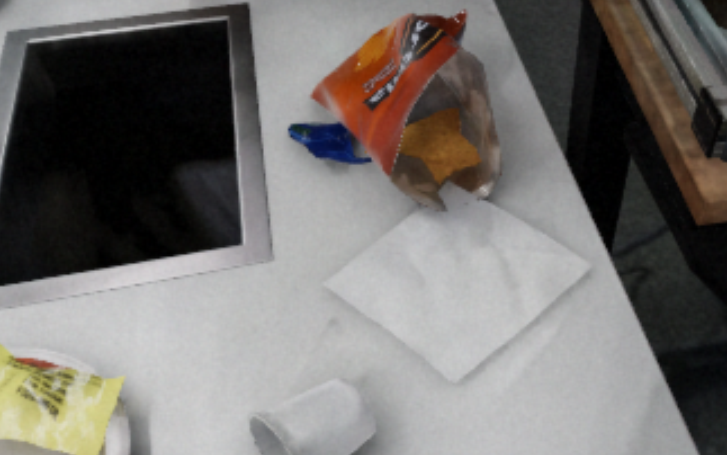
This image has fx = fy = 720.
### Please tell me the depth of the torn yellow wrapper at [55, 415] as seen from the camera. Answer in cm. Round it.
Its depth is about 39cm.

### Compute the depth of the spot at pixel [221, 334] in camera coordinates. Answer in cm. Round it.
About 43cm.

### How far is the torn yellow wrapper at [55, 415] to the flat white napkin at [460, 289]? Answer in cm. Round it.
approx 22cm

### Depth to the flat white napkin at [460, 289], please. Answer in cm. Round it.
The camera is 42cm from the flat white napkin at [460, 289].

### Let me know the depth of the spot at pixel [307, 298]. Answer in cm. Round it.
I'd say 44cm.

